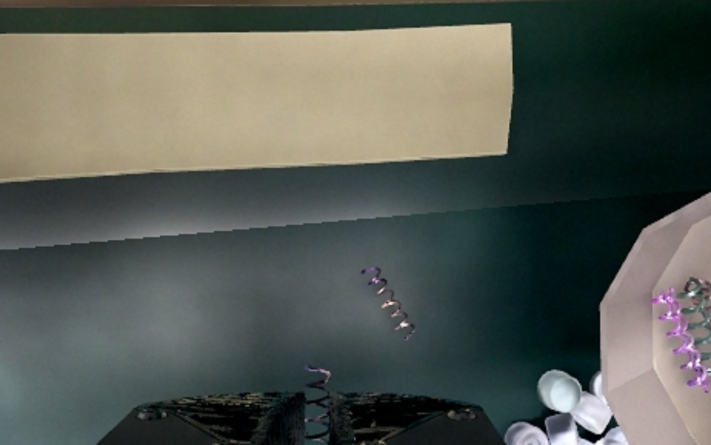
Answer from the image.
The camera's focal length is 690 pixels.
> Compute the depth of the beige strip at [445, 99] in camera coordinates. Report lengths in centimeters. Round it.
~22 centimeters
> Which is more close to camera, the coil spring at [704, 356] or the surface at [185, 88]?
the coil spring at [704, 356]
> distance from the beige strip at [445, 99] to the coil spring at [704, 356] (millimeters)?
~102 millimeters
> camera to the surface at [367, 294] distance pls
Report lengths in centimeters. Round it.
~22 centimeters
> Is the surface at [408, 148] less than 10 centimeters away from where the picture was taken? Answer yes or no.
no
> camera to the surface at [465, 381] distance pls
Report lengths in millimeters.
~225 millimeters
